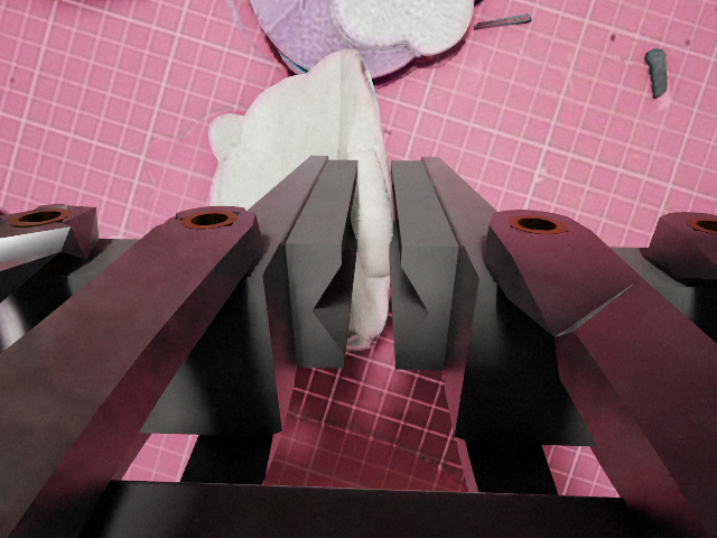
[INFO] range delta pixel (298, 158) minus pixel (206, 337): 0.10 metres.
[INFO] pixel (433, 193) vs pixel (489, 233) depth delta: 0.03 metres.
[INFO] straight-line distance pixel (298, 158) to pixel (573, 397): 0.14 metres.
